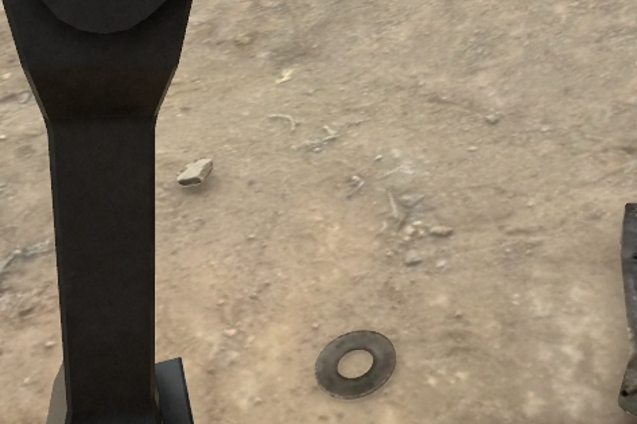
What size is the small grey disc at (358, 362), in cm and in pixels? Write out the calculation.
True size ≈ 5.6 cm
Edge pixels: (317, 383), (393, 345)
Size in the image = √((393 − 317)² + (383 − 345)²) = 85 px
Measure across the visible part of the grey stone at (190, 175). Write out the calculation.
True size ≈ 3.5 cm
Edge pixels: (179, 184), (211, 161)
Size in the image = √((211 − 179)² + (184 − 161)²) = 39 px
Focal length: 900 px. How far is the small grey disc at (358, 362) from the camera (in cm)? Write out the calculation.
Depth = focal length × true size / size in the image = 900 × 5.6 / 85 = 59.3 cm
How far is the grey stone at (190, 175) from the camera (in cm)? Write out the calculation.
Depth = focal length × true size / size in the image = 900 × 3.5 / 39 = 80.8 cm
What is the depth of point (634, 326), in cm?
57.7
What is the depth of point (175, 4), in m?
0.279
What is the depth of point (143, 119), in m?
0.312
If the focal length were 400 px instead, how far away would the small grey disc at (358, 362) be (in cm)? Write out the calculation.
Depth = focal length × true size / size in the image = 400 × 5.6 / 85 = 26.4 cm
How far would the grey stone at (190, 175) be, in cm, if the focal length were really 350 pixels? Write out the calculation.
Depth = focal length × true size / size in the image = 350 × 3.5 / 39 = 31.4 cm
